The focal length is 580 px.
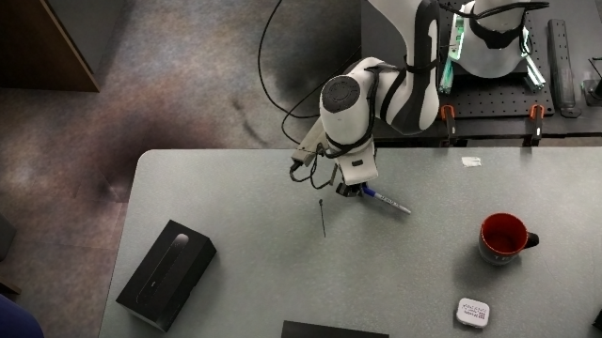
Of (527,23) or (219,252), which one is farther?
(527,23)

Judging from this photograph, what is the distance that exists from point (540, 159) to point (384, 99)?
0.49m

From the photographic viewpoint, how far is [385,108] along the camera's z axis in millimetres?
1037

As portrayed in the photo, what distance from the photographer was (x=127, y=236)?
52.27 inches

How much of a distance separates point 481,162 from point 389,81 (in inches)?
16.15

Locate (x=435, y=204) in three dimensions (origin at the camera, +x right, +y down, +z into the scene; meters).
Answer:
(0.296, 0.078, 1.288)

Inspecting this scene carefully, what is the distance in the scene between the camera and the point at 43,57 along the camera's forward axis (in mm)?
2381

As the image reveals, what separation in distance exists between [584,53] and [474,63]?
1.008 ft

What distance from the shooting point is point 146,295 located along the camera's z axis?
3.841ft

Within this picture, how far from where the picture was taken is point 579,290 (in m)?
1.16

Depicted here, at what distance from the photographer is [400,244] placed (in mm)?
1250

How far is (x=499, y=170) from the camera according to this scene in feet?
4.31

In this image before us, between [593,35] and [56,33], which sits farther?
[56,33]

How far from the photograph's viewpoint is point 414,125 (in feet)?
3.36

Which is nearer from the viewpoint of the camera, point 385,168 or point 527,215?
point 527,215

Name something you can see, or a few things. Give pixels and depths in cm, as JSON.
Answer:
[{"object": "small white tin", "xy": [478, 312], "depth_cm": 114.5}, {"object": "black cup", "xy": [500, 229], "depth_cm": 121.7}, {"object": "white marker", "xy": [387, 200], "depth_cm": 127.5}]

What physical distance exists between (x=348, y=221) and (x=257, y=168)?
256mm

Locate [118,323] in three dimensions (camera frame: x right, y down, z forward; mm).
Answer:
(-382, 325, 1226)
